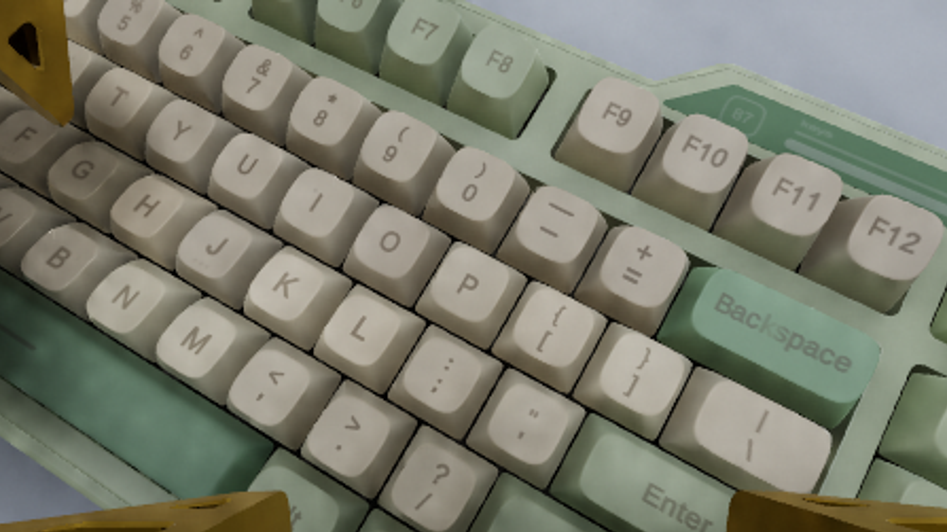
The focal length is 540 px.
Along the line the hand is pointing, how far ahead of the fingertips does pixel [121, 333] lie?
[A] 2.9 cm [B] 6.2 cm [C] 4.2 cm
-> C
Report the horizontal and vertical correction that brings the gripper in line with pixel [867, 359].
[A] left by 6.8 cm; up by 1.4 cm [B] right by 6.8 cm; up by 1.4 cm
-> B
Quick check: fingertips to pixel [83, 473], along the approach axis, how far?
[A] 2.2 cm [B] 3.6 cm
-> B
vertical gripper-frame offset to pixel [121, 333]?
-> up by 1.6 cm
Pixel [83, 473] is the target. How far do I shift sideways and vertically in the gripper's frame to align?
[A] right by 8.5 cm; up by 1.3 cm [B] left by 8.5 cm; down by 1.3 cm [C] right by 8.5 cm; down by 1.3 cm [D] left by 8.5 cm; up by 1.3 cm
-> B
